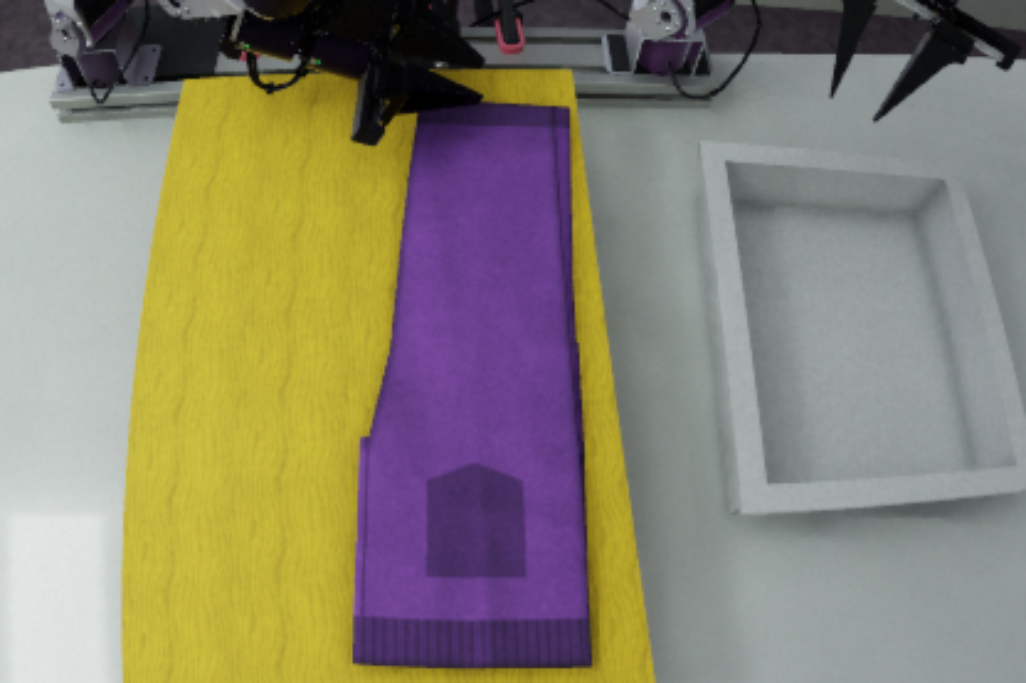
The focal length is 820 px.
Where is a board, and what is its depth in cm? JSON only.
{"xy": [240, 477], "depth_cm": 51.5}
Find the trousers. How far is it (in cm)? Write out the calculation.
Position in the image: (487, 297)
Opposite edges: (379, 384), (581, 384)
Size in the image = 581 - 379 = 202 px
Real size ≈ 14.4 cm
Depth = focal length × real size / size in the image = 820 × 14.4 / 202 = 58.5 cm
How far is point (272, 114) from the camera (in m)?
0.665
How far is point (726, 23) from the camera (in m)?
2.035
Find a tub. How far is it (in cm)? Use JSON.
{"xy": [879, 250], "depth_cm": 82.5}
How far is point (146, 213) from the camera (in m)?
0.707
